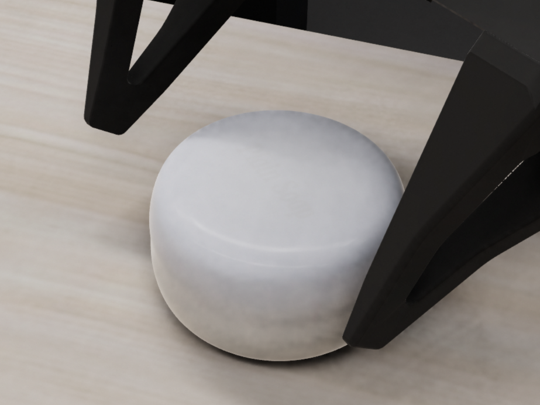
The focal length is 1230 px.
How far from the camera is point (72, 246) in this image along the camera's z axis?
13.37 inches

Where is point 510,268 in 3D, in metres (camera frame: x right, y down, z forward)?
(0.066, 0.018, 0.336)

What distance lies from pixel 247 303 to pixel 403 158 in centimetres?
9.8

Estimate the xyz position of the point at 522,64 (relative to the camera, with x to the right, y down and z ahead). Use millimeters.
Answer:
(48, -26, 232)

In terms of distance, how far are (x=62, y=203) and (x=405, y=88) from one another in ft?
0.382

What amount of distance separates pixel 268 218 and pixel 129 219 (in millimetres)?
66

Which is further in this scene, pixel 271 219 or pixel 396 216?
pixel 271 219

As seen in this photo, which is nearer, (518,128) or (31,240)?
(518,128)

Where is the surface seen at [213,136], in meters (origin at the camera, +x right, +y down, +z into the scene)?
(-0.015, -0.017, 0.318)

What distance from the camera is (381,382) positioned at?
0.306m

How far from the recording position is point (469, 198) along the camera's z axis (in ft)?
0.818

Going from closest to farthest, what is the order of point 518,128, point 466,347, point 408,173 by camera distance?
1. point 518,128
2. point 466,347
3. point 408,173

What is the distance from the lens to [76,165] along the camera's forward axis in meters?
0.364

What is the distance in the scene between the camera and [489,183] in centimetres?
24.8

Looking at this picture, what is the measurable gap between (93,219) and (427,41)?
733 millimetres

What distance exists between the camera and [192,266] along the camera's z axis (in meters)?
0.293

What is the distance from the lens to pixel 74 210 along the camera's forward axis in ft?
1.149

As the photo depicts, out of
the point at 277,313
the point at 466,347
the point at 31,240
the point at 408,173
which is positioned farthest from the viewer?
the point at 408,173

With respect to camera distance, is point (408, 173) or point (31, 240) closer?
point (31, 240)

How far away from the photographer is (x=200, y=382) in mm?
306

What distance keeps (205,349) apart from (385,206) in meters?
0.059

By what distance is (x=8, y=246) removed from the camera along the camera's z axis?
1.113 feet

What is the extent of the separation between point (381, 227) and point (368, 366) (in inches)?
1.49
